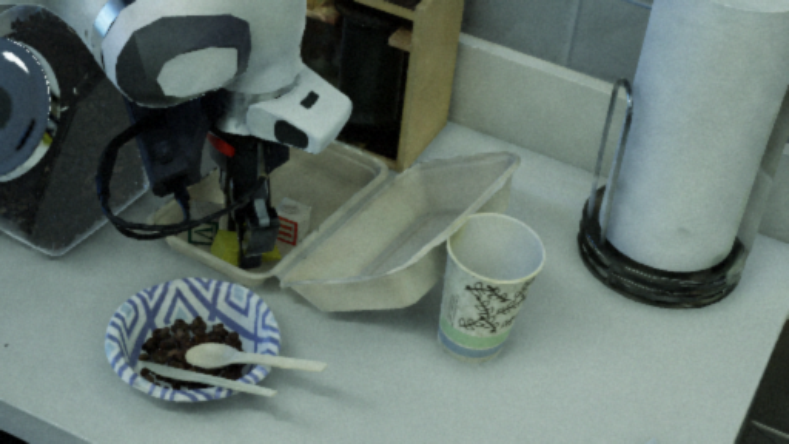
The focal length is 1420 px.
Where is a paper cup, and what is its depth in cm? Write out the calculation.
Position in the image: (510, 265)
Endpoints: (443, 350), (511, 217)
Apparent size = √((511 − 443)² + (350 − 217)²) = 149 px
True size ≈ 13.6 cm
Depth = focal length × true size ÷ apparent size = 1420 × 13.6 ÷ 149 = 129.6 cm
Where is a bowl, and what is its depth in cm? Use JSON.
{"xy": [253, 315], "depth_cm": 127.3}
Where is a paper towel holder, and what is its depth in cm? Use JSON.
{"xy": [586, 230], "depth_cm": 140.1}
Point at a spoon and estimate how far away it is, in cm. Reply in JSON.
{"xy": [205, 358], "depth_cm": 124.7}
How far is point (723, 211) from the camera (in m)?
1.325
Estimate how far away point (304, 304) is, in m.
1.329
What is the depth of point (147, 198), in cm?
142.9
